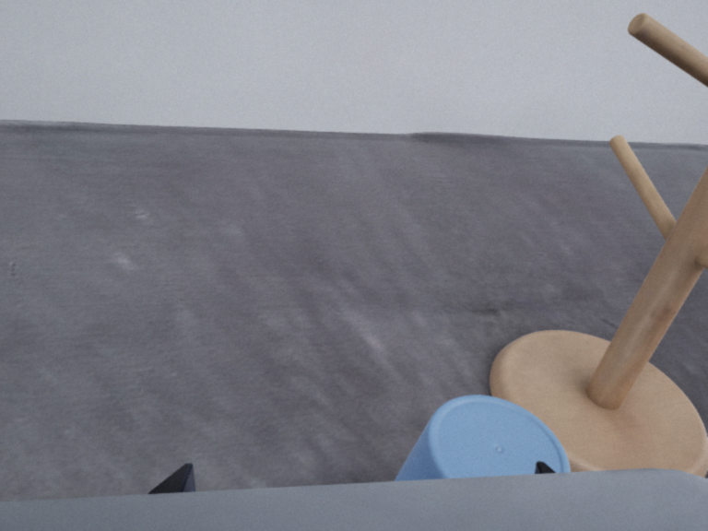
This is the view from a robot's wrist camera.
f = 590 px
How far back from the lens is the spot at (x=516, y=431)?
~236 millimeters
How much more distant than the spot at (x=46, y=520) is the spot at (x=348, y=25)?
~651 millimeters
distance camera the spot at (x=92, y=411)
~339 millimeters
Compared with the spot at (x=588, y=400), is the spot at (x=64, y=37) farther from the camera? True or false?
true
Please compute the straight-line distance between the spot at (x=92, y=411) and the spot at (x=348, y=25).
~518 millimeters
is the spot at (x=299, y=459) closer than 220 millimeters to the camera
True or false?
false
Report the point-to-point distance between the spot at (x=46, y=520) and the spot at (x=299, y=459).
~319 millimeters
